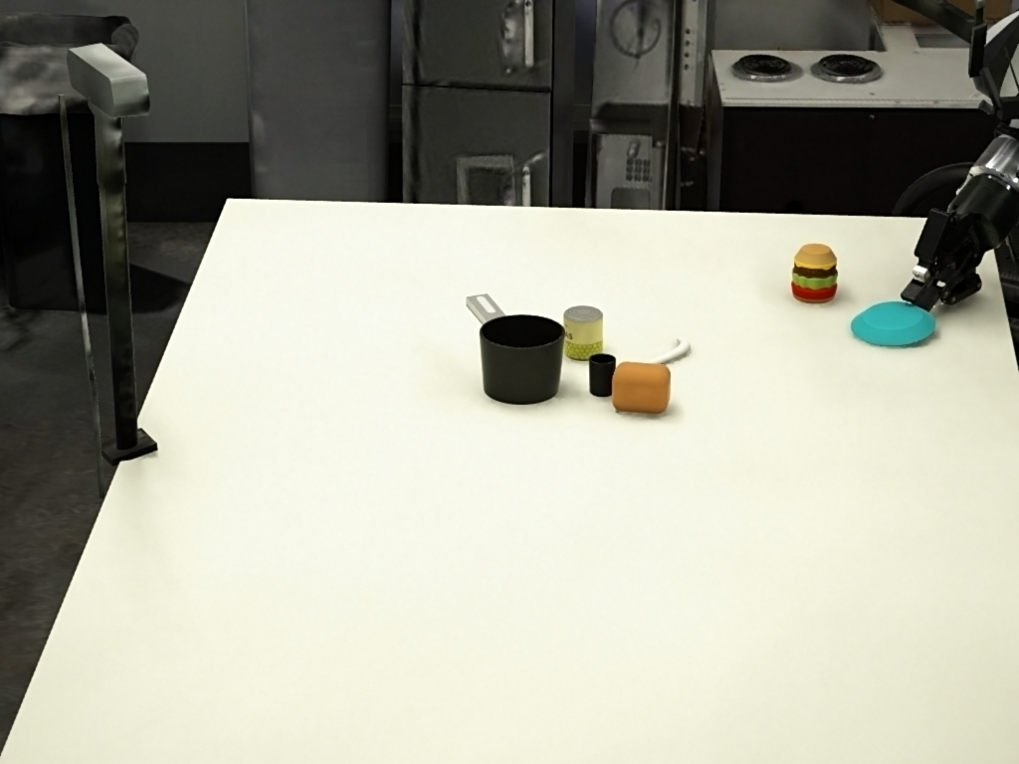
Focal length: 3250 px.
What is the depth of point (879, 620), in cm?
303.9
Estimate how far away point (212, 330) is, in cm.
367.0
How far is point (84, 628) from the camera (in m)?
3.014
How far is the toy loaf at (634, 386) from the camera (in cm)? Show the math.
True size ≈ 6.2 cm
Edge pixels: (612, 385), (670, 390)
Size in pixels = √((670 − 612)² + (390 − 385)²) = 58 px
Distance = focal length × true size / size in pixels = 3250 × 6.2 / 58 = 347.4 cm
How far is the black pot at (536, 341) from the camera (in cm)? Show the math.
True size ≈ 9.2 cm
Edge pixels: (480, 354), (564, 336)
Size in pixels = √((564 − 480)² + (354 − 336)²) = 86 px
Distance = focal length × true size / size in pixels = 3250 × 9.2 / 86 = 347.7 cm
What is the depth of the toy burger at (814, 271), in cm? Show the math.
True size ≈ 6.9 cm
Edge pixels: (814, 243), (814, 304)
Size in pixels = 304 − 243 = 61 px
Distance = focal length × true size / size in pixels = 3250 × 6.9 / 61 = 367.6 cm
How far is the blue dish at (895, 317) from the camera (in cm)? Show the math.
True size ≈ 9.6 cm
Edge pixels: (851, 323), (936, 323)
Size in pixels = 936 − 851 = 85 px
Distance = focal length × true size / size in pixels = 3250 × 9.6 / 85 = 367.1 cm
